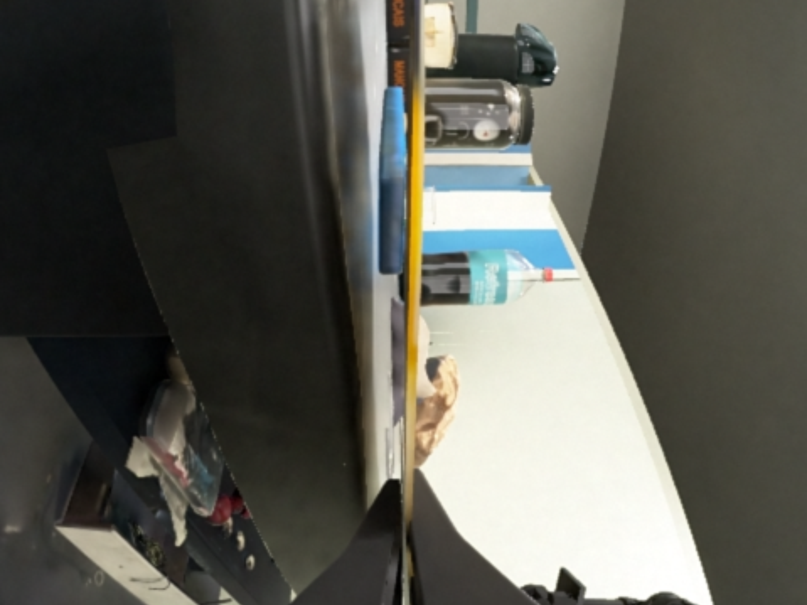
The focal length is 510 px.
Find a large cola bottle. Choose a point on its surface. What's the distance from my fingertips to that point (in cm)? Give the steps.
Where the fingertips would meet: pixel (404, 493), depth ≈ 11.1 cm
Large cola bottle: pixel (442, 280), depth ≈ 99.5 cm
Forward = object depth − fingertip depth = 99.5 − 11.1 = 88.4 cm
Right of the fingertips ≈ 5.4 cm
Down from the fingertips ≈ -9.7 cm
Distance = √(forward² + right² + down²) = √(88.4² + 5.4² + (-9.7)²) = 89.1 cm
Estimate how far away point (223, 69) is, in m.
0.060
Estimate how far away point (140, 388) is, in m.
0.971
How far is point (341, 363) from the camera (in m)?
0.099
